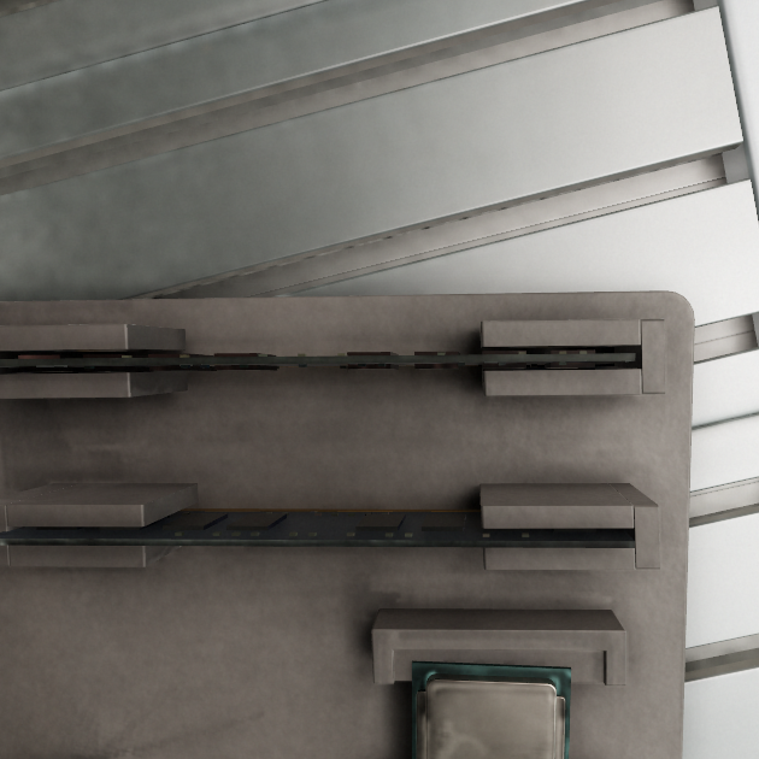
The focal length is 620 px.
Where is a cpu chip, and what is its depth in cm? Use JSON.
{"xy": [511, 724], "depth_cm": 14.0}
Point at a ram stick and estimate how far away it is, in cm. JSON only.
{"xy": [422, 359], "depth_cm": 11.8}
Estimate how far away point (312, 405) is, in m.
0.150
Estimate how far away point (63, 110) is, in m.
0.151
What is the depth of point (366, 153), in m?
0.149
